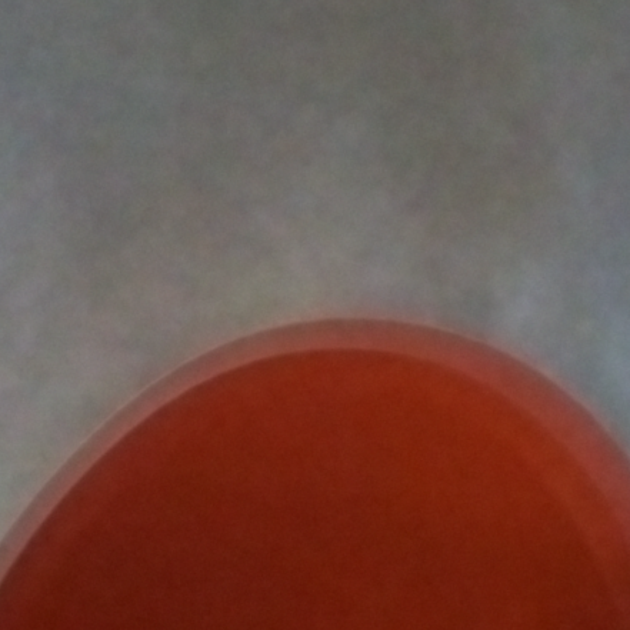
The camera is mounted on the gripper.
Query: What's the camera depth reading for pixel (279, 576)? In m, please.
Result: 0.085
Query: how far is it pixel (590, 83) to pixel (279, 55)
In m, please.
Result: 0.027
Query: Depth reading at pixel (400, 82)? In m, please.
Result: 0.149
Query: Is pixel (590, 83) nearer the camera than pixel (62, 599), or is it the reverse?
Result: pixel (62, 599)
